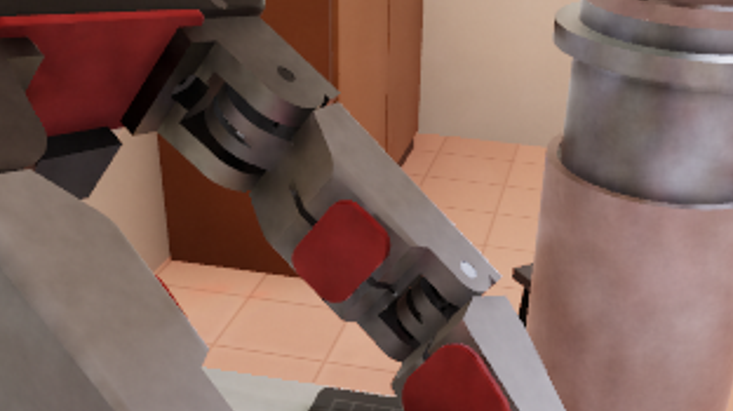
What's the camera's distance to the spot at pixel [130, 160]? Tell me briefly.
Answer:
Close to 206 cm.
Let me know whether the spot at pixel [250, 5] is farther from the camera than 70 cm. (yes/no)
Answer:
no
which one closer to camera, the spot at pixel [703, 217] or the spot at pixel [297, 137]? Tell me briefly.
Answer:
The spot at pixel [297, 137] is closer to the camera.
